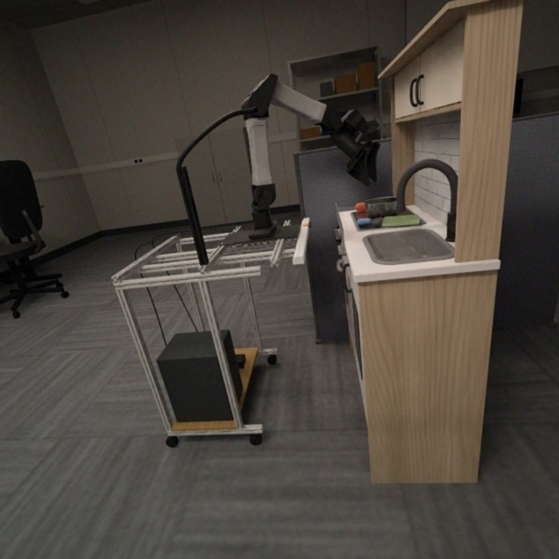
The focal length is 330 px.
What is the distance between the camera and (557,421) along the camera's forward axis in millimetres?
1037

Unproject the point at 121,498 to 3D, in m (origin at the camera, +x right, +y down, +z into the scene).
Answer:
(-0.480, 0.665, 1.013)

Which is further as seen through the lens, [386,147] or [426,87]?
[386,147]

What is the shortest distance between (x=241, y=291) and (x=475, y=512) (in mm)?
1800

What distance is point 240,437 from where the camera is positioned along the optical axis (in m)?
1.165

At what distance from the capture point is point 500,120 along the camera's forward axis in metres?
0.576

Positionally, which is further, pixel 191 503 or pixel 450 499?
pixel 191 503

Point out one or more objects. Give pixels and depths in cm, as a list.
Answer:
- green cloth (407, 222): 97.1 cm

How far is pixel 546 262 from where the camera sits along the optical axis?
138.2 centimetres

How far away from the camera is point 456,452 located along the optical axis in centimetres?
86.7

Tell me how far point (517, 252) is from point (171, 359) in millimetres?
1409

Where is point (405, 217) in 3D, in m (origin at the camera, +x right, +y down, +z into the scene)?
(0.384, -0.187, 1.017)

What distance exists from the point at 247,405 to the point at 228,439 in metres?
0.166

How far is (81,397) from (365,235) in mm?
1430

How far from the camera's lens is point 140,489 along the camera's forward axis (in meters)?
1.034

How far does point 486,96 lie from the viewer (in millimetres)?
565

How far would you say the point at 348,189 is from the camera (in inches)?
53.24

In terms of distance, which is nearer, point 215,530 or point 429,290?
point 429,290
